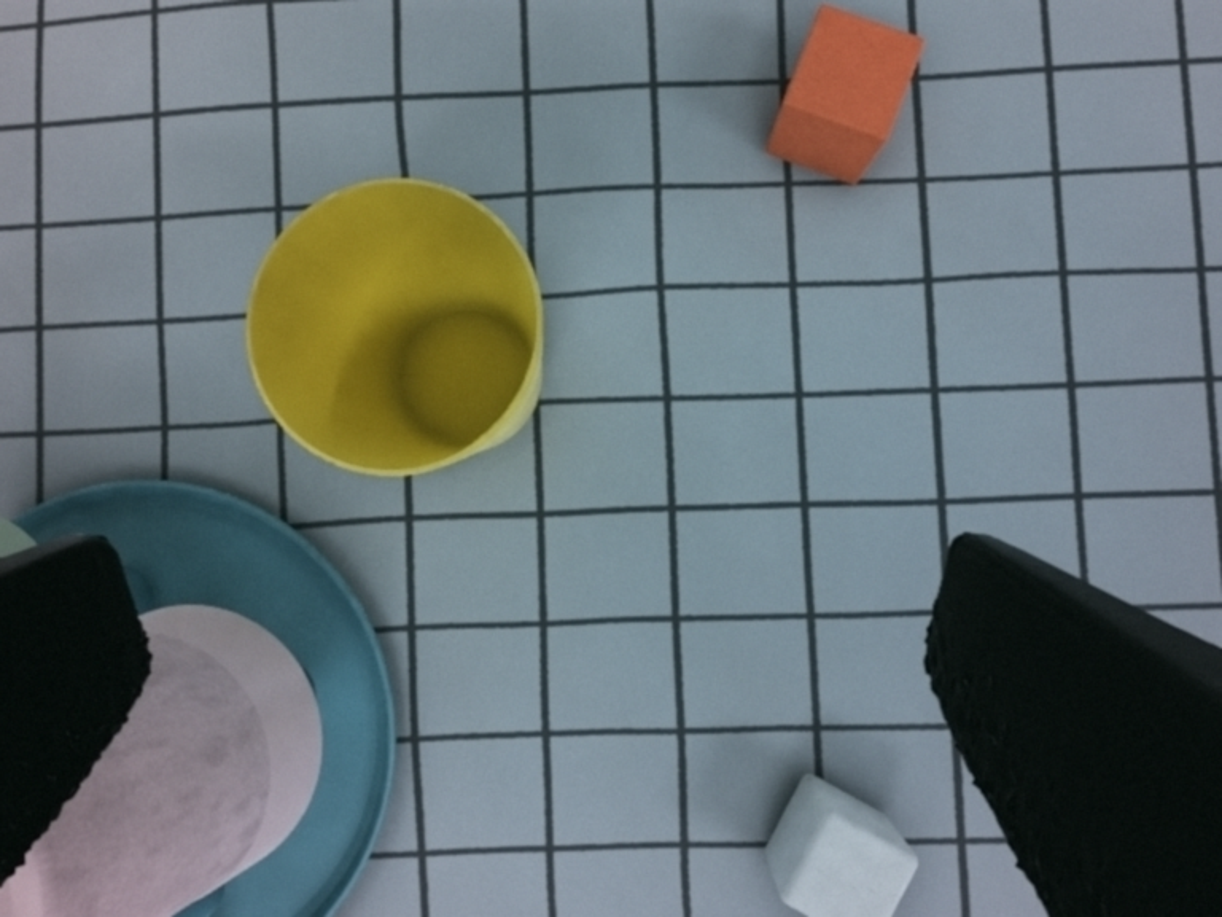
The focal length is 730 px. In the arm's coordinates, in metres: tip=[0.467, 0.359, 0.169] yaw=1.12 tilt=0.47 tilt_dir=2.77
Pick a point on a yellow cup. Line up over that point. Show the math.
Yellow cup: pixel (338, 322)
Going straight down, the gripper lands at: (602, 530)
Error right in the picture ≈ -0.080 m
Error up in the picture ≈ 0.066 m
Picture right, in the arm's axes = (cos(yaw), sin(yaw)) = (cos(1.12), sin(1.12)) = (0.436, 0.900)
Picture up, in the arm's axes = (-sin(yaw), cos(yaw)) = (-0.900, 0.436)
Move = error right * picture right + error up * picture up = -0.080 * (0.436, 0.900) + 0.066 * (-0.900, 0.436) = (-0.094, -0.043) m
Target = tip + move = (0.467, 0.359) + (-0.094, -0.043) = (0.373, 0.316) m
Length of the move = sqrt((-0.094)^2 + (-0.043)^2) = 0.103 m
Lined up before moving (within 0.02 m)? 0.103 >= 0.02, so no
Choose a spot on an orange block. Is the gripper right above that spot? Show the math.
Orange block: pixel (869, 72)
Going straight down, the gripper lands at: (602, 530)
Error right in the picture ≈ 0.086 m
Error up in the picture ≈ 0.147 m
Picture right, in the arm's axes = (cos(yaw), sin(yaw)) = (cos(1.12), sin(1.12)) = (0.436, 0.900)
Picture up, in the arm's axes = (-sin(yaw), cos(yaw)) = (-0.900, 0.436)
Move = error right * picture right + error up * picture up = 0.086 * (0.436, 0.900) + 0.147 * (-0.900, 0.436) = (-0.095, 0.141) m
Target = tip + move = (0.467, 0.359) + (-0.095, 0.141) = (0.372, 0.500) m
Length of the move = sqrt((-0.095)^2 + 0.141^2) = 0.170 m
Lined up (within 0.02 m)? 0.170 >= 0.02, so no
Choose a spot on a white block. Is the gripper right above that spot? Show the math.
White block: pixel (855, 847)
Going straight down, the gripper lands at: (602, 530)
Error right in the picture ≈ 0.079 m
Error up in the picture ≈ -0.094 m
Picture right, in the arm's axes = (cos(yaw), sin(yaw)) = (cos(1.12), sin(1.12)) = (0.436, 0.900)
Picture up, in the arm's axes = (-sin(yaw), cos(yaw)) = (-0.900, 0.436)
Move = error right * picture right + error up * picture up = 0.079 * (0.436, 0.900) + (-0.094) * (-0.900, 0.436) = (0.119, 0.030) m
Target = tip + move = (0.467, 0.359) + (0.119, 0.030) = (0.586, 0.389) m
Length of the move = sqrt(0.119^2 + 0.030^2) = 0.123 m
Lined up (within 0.02 m)? 0.123 >= 0.02, so no
